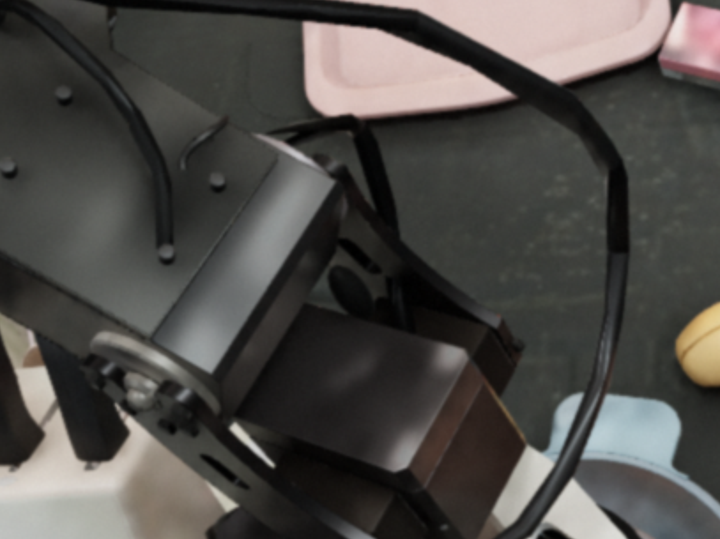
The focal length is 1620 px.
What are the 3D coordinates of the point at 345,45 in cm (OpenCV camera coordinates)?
(-0.6, -9.2, 66.0)

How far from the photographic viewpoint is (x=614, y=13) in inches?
24.57

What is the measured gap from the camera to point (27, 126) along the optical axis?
29.5cm

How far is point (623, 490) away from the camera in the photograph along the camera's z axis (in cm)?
50.8

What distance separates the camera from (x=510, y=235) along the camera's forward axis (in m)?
0.598

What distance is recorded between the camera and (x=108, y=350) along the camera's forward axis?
0.294 m

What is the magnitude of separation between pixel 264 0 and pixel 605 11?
367 millimetres

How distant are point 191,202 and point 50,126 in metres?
0.029

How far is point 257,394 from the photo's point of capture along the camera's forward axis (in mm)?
331

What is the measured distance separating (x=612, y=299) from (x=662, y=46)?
288 mm

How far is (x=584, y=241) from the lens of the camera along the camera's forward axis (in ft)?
1.927

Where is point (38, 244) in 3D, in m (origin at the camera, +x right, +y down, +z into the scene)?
(-0.056, -0.004, 0.286)

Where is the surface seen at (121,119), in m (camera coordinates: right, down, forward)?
(-0.043, -0.027, 0.296)

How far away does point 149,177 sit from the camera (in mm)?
293

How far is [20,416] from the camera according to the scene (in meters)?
0.463
